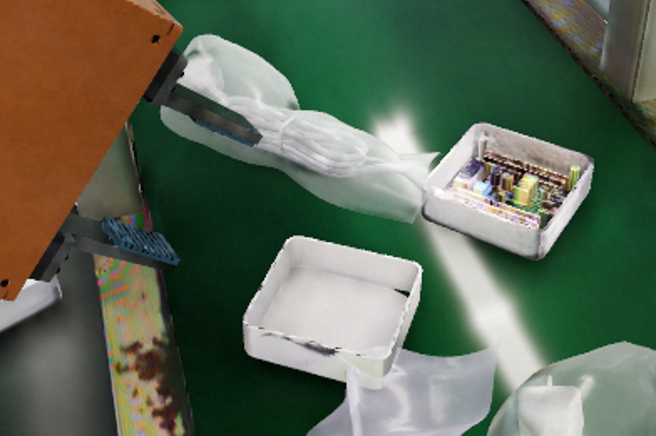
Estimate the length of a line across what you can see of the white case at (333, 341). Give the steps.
True size ≈ 15.4 cm
Endpoints: (243, 322), (493, 377)
Size in pixels = √((493 − 243)² + (377 − 322)²) = 256 px
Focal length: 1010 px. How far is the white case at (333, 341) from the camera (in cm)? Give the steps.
Depth = focal length × true size / size in pixels = 1010 × 15.4 / 256 = 60.8 cm
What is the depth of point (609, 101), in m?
0.804
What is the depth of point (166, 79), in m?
0.463
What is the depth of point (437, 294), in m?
0.662
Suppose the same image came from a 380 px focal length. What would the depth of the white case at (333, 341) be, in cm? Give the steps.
Depth = focal length × true size / size in pixels = 380 × 15.4 / 256 = 22.9 cm
